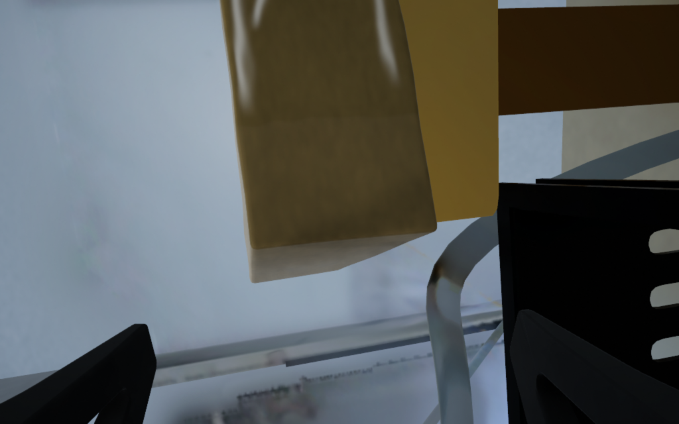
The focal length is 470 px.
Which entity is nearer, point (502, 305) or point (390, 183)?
point (390, 183)

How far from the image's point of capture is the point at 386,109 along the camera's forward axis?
6.23 inches

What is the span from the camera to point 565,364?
89 millimetres

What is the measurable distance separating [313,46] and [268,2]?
21 mm

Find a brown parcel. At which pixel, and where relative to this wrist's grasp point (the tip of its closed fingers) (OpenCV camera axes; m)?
(325, 209), offset (-0.003, -0.031, 0.035)

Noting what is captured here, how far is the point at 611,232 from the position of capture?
0.250m

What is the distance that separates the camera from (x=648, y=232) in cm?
25.5

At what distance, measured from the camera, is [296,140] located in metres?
0.150

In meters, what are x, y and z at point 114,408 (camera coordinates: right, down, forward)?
(-0.049, 0.043, 0.101)

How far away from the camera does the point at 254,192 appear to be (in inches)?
5.72

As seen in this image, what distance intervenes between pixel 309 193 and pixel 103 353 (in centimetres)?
7.5

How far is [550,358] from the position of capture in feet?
0.309

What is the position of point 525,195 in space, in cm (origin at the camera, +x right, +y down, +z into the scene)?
(8.9, -0.8, 22.4)

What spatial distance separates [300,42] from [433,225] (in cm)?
7.6

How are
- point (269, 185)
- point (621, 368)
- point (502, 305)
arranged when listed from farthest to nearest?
point (502, 305) → point (269, 185) → point (621, 368)

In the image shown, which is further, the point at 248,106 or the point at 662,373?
the point at 662,373

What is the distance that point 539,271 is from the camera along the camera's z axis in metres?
0.243

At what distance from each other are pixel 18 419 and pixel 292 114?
108 millimetres
